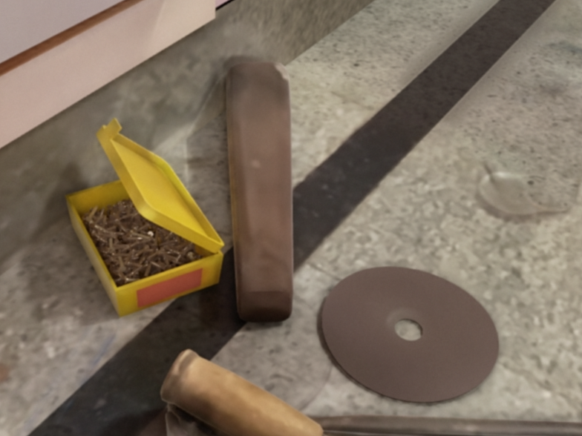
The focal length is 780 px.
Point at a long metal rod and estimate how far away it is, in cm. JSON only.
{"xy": [364, 423], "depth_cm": 48.7}
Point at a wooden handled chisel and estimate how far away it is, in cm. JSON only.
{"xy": [206, 397], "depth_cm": 44.4}
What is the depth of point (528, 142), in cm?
73.8
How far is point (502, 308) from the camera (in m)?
0.58
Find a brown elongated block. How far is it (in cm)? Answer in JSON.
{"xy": [259, 258], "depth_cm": 55.0}
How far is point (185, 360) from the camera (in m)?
0.45
